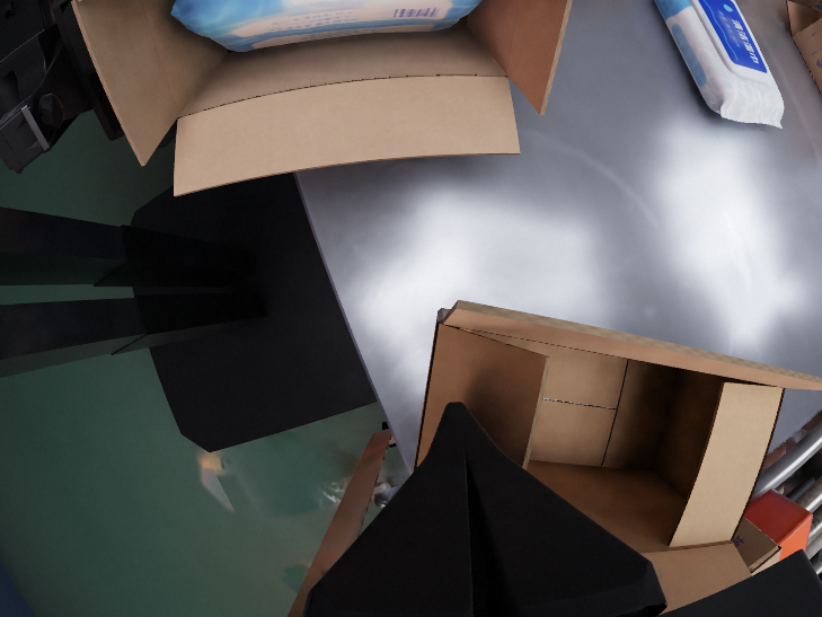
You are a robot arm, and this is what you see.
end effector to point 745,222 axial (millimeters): 142
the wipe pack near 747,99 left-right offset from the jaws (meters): right: 0.230
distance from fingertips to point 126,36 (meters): 0.198
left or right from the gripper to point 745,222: right
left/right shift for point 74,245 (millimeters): left: 376
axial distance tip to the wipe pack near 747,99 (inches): 5.9
